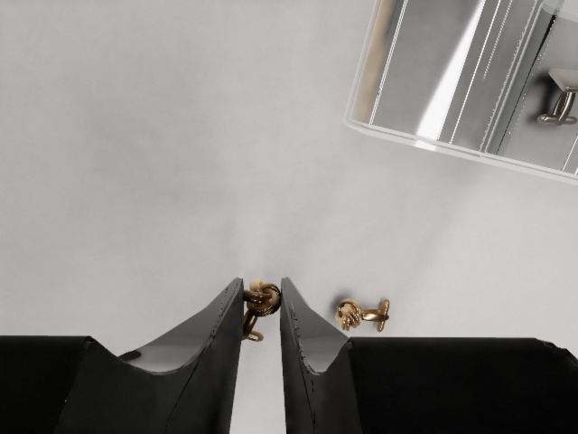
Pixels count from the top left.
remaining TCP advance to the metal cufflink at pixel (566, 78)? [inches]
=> Approximately 2.6 in.
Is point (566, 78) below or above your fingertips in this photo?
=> Above.
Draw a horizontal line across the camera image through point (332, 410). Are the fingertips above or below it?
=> Above.
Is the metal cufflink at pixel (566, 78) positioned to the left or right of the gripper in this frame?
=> Right.
